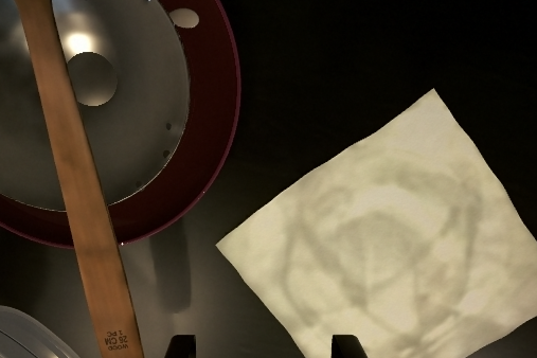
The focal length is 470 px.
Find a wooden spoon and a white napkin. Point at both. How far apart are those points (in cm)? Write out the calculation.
Wooden spoon: pixel (90, 252), depth: about 23.7 cm
White napkin: pixel (427, 289), depth: about 30.4 cm
Gap across the image: about 19.6 cm
Depth gap = 30.4 - 23.7 = 6.7 cm
Total distance = sqrt(gap across the image^2 + depth gap^2) = sqrt(19.6^2 + 6.7^2) = 20.7 cm
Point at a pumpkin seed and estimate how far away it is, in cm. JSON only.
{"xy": [179, 19], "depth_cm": 26.7}
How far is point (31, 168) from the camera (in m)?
0.258
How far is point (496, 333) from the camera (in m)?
0.309
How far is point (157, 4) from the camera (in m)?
0.223
